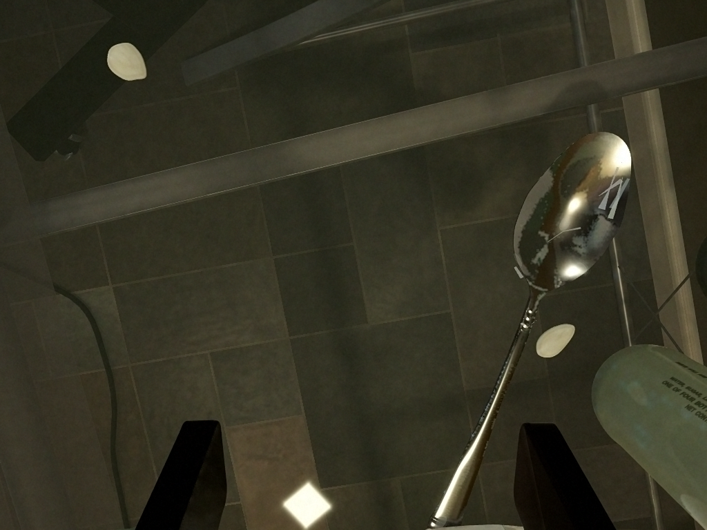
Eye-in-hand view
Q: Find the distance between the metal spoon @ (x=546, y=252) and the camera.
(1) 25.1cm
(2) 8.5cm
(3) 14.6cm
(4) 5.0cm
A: (1) 25.1cm
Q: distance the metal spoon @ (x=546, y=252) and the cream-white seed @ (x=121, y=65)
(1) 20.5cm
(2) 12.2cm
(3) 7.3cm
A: (1) 20.5cm
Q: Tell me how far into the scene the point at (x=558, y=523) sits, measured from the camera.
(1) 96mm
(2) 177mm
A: (1) 96mm
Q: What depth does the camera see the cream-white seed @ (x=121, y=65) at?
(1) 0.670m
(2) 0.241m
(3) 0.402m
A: (2) 0.241m
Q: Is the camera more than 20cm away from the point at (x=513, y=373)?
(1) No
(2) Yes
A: (2) Yes
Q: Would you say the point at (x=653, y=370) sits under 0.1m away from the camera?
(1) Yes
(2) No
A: (2) No
